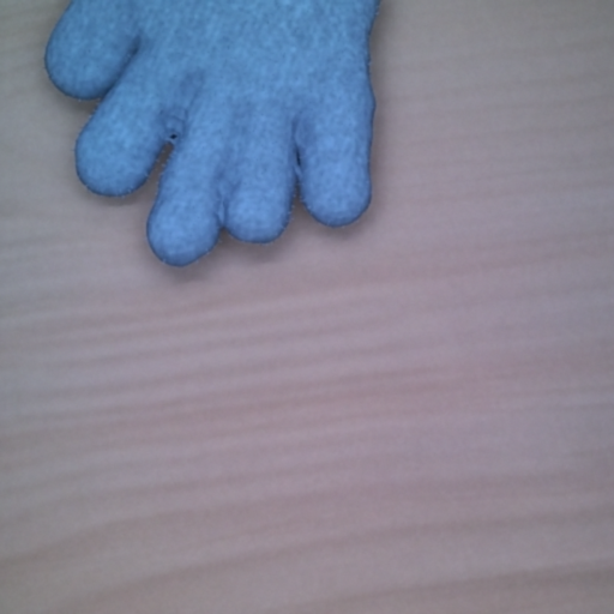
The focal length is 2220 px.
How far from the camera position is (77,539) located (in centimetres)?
53.7

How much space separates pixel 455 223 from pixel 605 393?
56mm

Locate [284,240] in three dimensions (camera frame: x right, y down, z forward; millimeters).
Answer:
(-6, -17, 553)

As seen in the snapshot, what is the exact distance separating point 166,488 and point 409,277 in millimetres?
80

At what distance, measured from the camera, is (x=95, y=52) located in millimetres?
549

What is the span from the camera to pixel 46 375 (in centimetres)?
54.5

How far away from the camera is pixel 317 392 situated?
545 millimetres

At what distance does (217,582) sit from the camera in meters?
0.535

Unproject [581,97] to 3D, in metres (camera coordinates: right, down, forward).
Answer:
(0.069, -0.053, 0.561)

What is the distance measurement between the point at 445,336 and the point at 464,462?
32 millimetres

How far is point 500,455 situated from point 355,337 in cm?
4.6

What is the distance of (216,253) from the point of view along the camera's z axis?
1.811 feet

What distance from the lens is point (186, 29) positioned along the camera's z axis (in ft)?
1.798

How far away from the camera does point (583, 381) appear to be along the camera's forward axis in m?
0.546
